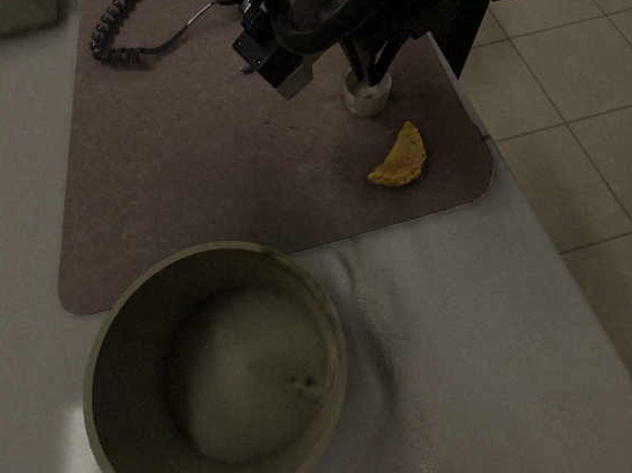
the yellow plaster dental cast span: 53 millimeters
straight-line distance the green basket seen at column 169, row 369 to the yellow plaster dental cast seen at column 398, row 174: 241 millimeters
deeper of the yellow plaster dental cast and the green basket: the yellow plaster dental cast
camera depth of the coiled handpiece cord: 378 millimeters
